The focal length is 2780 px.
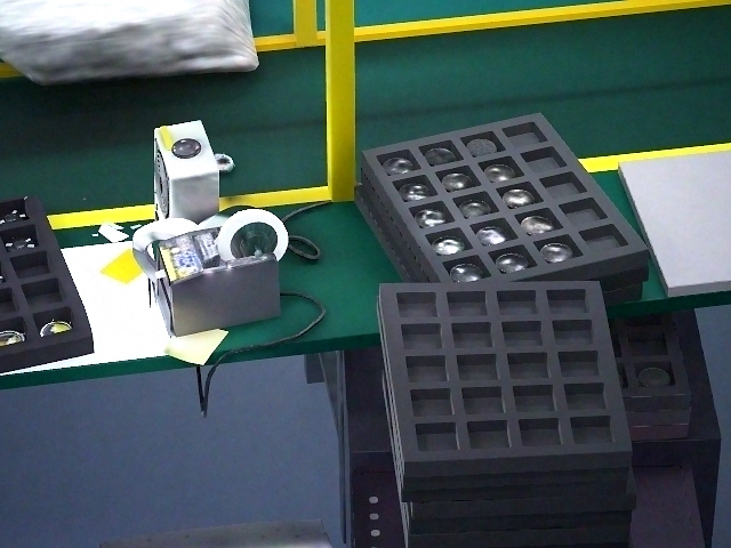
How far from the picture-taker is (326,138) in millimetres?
4889

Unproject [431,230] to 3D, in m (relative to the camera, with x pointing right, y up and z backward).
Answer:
(0.107, 0.071, -4.515)

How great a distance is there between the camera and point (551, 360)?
4.184 m

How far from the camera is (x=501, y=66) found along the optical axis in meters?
5.057

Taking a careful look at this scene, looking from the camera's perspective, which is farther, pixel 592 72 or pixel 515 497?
pixel 592 72

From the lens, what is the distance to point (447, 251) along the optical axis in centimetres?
448.3

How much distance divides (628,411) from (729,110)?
2.182 ft

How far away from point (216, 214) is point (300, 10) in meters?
0.689

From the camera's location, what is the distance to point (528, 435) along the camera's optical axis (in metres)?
4.085

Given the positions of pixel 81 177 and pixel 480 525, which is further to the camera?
pixel 81 177

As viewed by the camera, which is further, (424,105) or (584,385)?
(424,105)

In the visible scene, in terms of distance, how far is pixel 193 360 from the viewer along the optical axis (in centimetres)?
441.7

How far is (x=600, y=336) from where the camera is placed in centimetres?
422.7

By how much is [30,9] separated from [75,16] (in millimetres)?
82

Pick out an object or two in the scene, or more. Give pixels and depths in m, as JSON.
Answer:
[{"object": "dark compartment tray", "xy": [42, 285], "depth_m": 4.521}, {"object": "flat white slab", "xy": [685, 209], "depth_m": 4.675}, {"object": "white sheet", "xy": [123, 339], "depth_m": 4.459}, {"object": "tape dispenser", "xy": [224, 280], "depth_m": 4.420}]

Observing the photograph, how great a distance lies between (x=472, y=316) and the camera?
13.997ft

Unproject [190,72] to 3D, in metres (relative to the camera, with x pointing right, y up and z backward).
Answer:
(-0.315, 0.363, -5.008)

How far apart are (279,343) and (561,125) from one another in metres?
0.771
